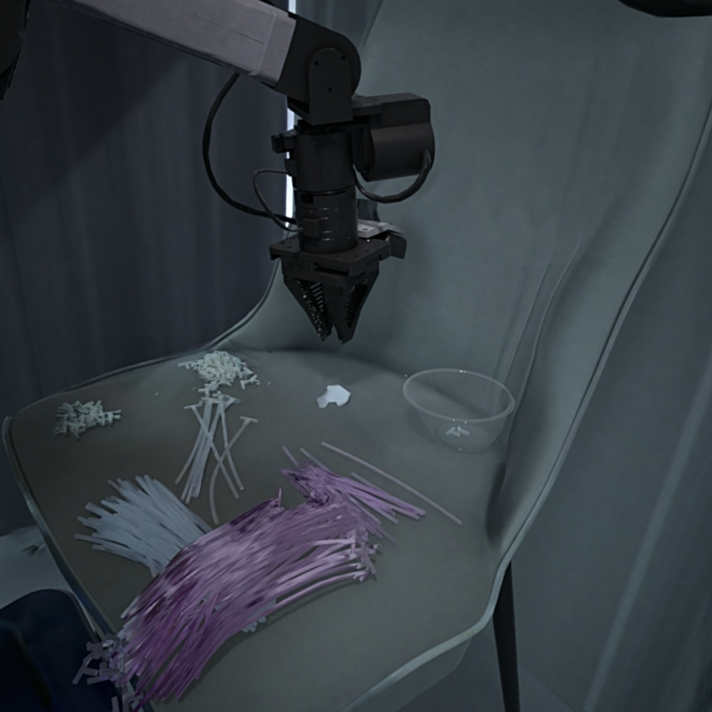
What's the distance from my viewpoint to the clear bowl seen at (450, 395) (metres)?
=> 0.709m
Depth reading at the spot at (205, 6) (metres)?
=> 0.492m
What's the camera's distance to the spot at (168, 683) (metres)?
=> 0.412m
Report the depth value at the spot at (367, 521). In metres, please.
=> 0.549m
